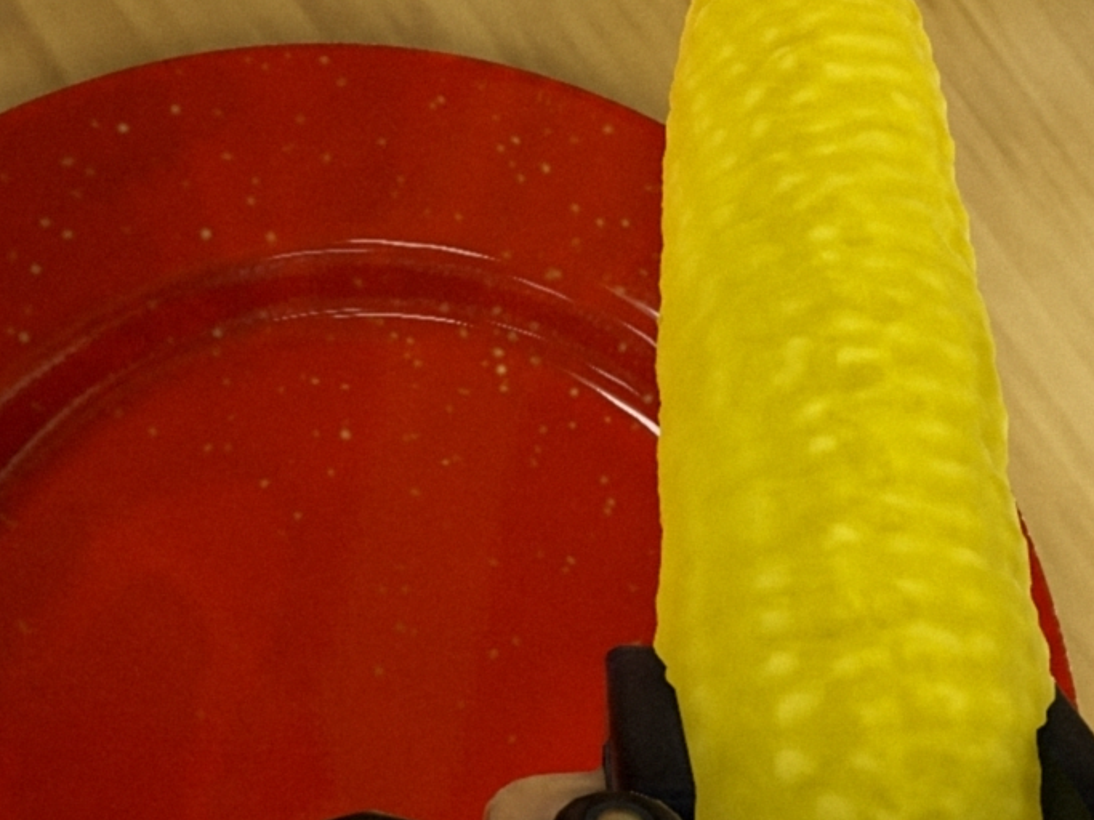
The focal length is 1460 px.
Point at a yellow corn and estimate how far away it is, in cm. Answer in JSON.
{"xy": [800, 676], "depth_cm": 14.3}
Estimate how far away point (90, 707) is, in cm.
23.9
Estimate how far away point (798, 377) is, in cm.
16.2
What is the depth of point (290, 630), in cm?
25.3
